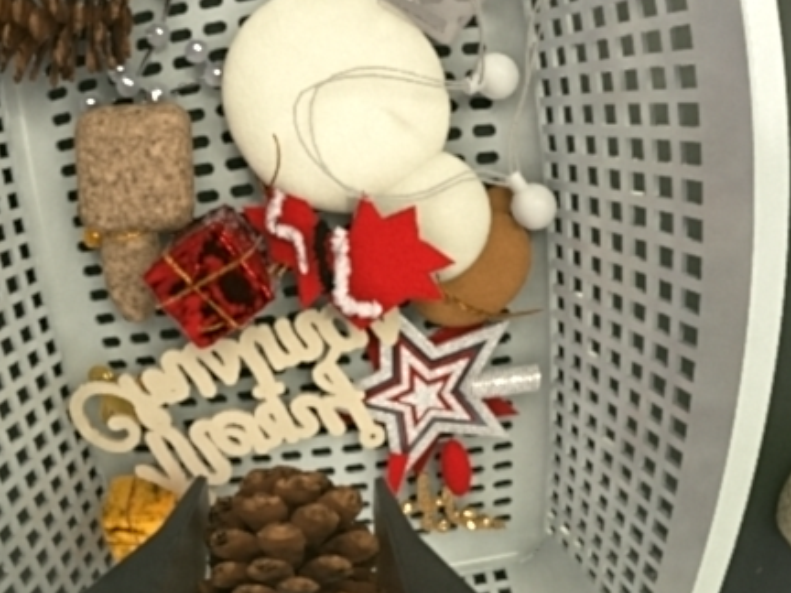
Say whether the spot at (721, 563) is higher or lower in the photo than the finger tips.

Lower.

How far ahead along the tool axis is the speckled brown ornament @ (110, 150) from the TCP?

~5.8 cm.

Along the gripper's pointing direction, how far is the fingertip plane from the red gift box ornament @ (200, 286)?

~4.5 cm.

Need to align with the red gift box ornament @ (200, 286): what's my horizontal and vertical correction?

Left by 3.2 cm, up by 5.0 cm.

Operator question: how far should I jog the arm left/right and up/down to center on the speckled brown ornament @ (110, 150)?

Left by 6.6 cm, up by 9.6 cm.

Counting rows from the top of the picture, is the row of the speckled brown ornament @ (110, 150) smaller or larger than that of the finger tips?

Smaller.

